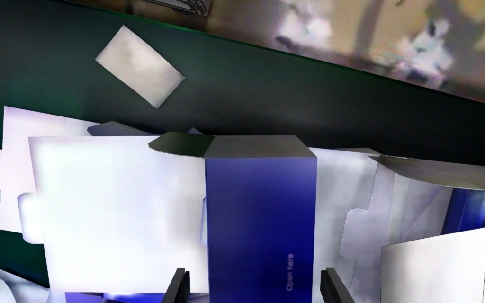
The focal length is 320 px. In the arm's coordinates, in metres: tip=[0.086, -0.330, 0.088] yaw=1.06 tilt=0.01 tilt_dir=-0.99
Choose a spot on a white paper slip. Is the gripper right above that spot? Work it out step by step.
White paper slip: pixel (149, 76)
Going straight down, the gripper lands at: (252, 226)
Gap right in the image ≈ -0.092 m
Gap up in the image ≈ 0.111 m
Image right, in the arm's axes = (cos(yaw), sin(yaw)) = (cos(1.06), sin(1.06)) = (0.489, 0.872)
Image up, in the arm's axes = (-sin(yaw), cos(yaw)) = (-0.872, 0.489)
Move = gap right * image right + gap up * image up = -0.092 * (0.489, 0.872) + 0.111 * (-0.872, 0.489) = (-0.142, -0.026) m
Goal = tip + move = (0.086, -0.330) + (-0.142, -0.026) = (-0.056, -0.356) m
Distance to move = sqrt((-0.142)^2 + (-0.026)^2) = 0.144 m
Lined up (within 0.02 m)? 0.144 >= 0.02, so no
